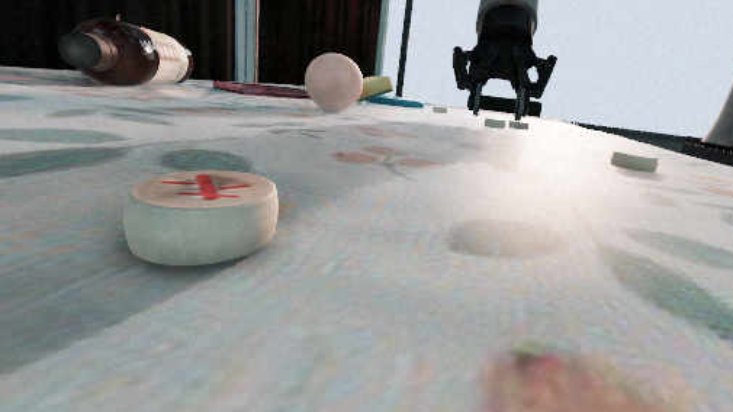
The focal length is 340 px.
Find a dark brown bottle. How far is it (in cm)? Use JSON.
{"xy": [167, 64], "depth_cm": 37.4}
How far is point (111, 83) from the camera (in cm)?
31.8
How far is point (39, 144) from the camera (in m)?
0.113
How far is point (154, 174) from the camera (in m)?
0.097
